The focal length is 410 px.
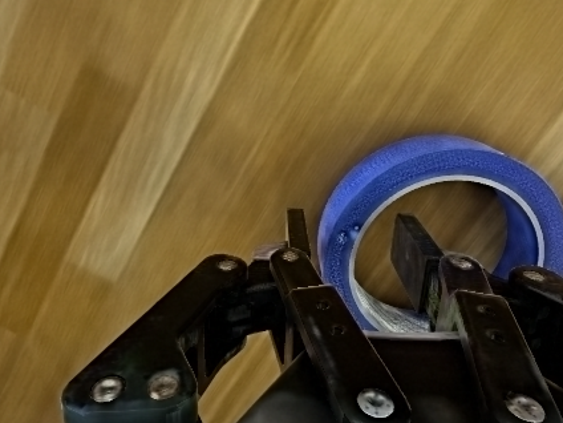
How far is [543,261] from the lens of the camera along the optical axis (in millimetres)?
177

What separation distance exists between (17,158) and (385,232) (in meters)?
0.172

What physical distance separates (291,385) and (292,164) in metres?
0.113

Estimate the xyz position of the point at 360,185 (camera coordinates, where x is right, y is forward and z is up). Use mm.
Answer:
(32, 165, 11)

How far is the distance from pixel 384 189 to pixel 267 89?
0.210ft

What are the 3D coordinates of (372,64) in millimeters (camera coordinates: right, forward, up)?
(38, 168, 62)

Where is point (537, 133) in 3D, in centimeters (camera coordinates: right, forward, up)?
(11.2, 18.0, 3.5)

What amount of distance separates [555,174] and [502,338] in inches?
5.17

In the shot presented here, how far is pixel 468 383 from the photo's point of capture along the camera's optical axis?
8.8 centimetres

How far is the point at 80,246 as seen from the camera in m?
0.199

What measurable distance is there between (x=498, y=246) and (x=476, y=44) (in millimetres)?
96

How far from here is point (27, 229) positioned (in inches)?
7.69

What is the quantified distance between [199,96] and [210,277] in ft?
0.295

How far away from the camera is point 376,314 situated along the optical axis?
19.6cm

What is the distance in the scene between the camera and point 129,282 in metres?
0.207

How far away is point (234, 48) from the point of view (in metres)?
0.164

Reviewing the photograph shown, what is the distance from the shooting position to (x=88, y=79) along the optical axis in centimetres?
16.8

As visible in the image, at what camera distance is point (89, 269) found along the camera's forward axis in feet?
0.670
